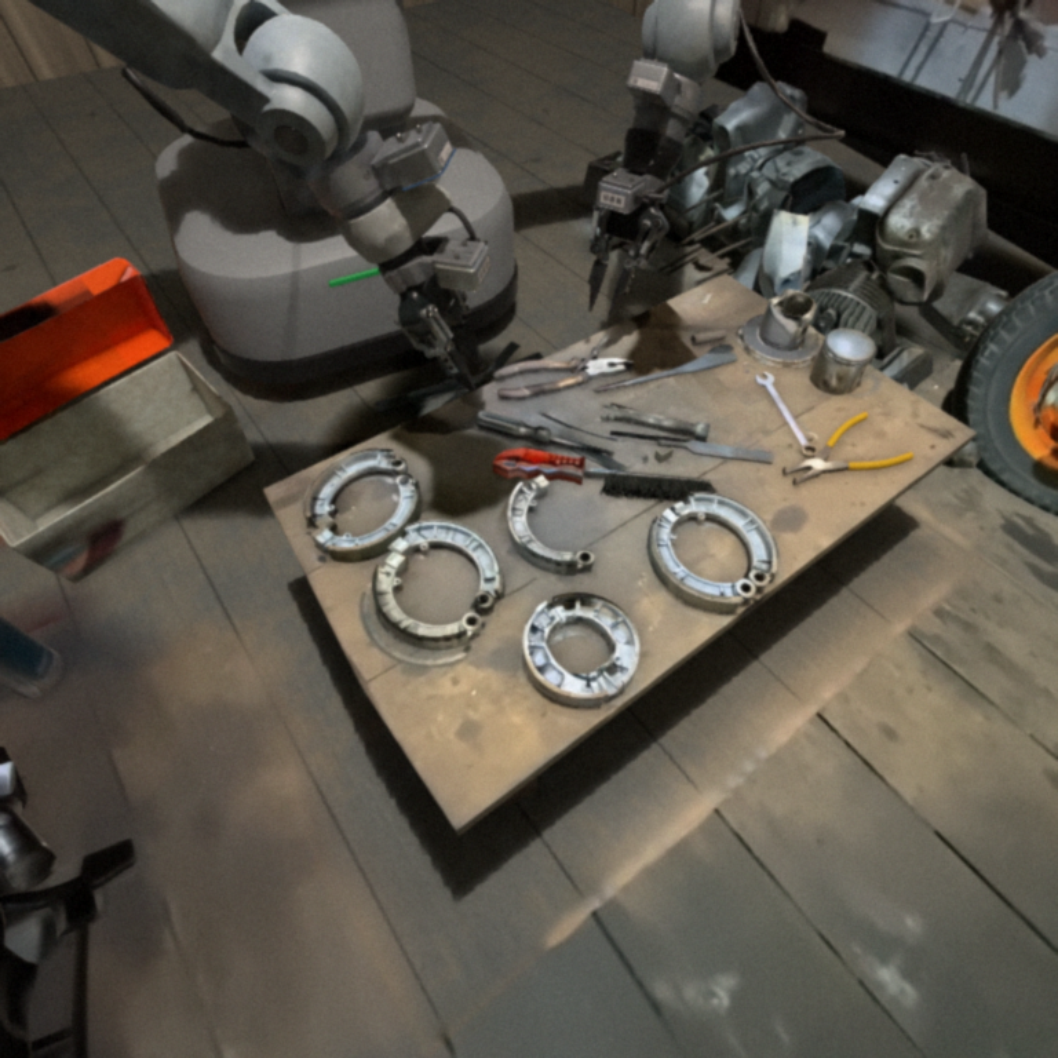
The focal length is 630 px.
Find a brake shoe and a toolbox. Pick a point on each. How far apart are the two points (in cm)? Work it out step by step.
Brake shoe: at (531, 546), depth: about 65.8 cm
Toolbox: at (90, 511), depth: about 87.7 cm
Difference in the image plane: about 61.1 cm
Depth difference = 87.7 - 65.8 = 21.9 cm
Distance = sqrt(difference in the image plane^2 + depth difference^2) = sqrt(61.1^2 + 21.9^2) = 64.9 cm
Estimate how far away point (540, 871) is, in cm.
70.7
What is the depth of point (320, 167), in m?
0.558
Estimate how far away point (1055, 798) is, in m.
0.738
